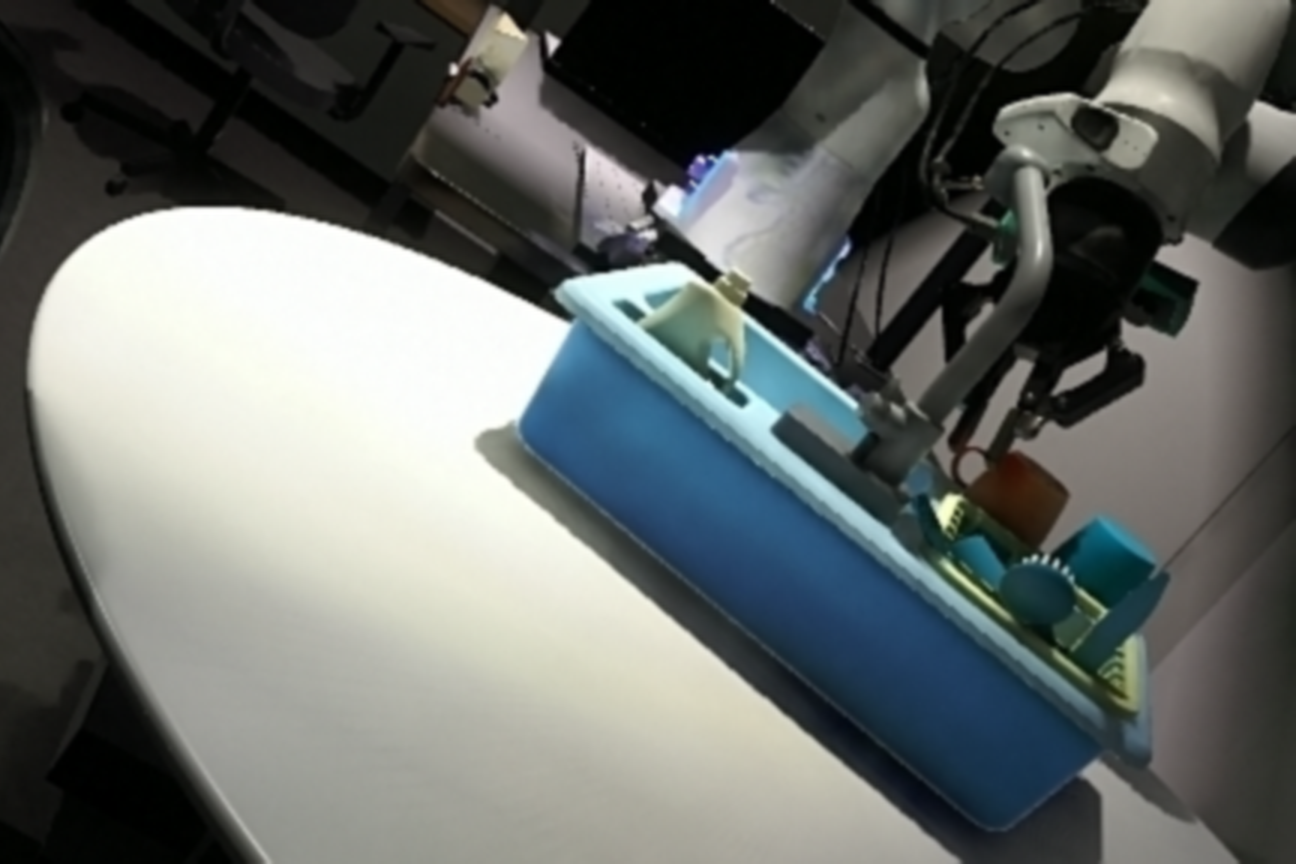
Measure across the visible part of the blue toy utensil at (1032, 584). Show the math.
Actual span ≈ 3.9 cm
Endpoints: (1011, 567), (1070, 617)
Span in the image = √((1070 - 1011)² + (617 - 567)²) = 77 px
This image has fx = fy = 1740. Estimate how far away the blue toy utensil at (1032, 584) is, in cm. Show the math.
Depth = focal length · actual span / span in the image = 1740 · 3.9 / 77 = 88.1 cm
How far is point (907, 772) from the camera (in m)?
0.94
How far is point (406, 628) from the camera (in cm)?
71.5
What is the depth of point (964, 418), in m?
1.05
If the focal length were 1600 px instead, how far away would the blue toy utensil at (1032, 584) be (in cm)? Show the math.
Depth = focal length · actual span / span in the image = 1600 · 3.9 / 77 = 81.0 cm
